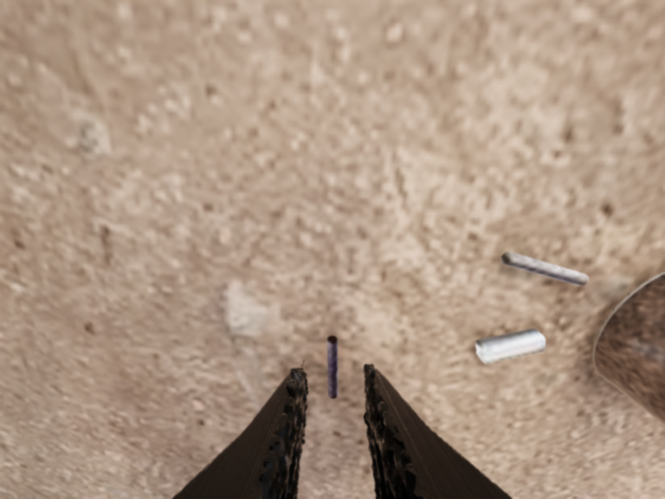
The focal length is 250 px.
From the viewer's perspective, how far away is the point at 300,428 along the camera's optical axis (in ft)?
0.252

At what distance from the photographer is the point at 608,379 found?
99 mm

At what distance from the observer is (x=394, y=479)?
2.00 inches

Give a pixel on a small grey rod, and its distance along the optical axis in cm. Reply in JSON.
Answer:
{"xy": [532, 266], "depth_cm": 8.4}

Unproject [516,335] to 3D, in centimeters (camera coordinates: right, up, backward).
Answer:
(6.8, -3.2, -9.4)

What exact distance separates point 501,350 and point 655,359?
0.138ft

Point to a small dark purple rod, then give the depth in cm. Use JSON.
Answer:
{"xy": [334, 365], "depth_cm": 9.6}

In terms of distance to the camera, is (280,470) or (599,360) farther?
(599,360)

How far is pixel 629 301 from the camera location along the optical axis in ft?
0.293

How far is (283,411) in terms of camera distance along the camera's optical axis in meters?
0.062

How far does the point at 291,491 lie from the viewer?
6.4cm

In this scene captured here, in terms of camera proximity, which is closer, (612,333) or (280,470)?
(280,470)

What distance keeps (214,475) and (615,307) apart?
133mm

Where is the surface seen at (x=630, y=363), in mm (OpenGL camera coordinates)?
(102, -39, -86)

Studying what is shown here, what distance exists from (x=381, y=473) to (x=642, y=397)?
0.095 m

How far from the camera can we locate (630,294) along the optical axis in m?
0.090

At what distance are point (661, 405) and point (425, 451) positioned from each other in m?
0.094

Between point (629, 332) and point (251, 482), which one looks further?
point (629, 332)

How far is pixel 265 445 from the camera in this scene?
50mm
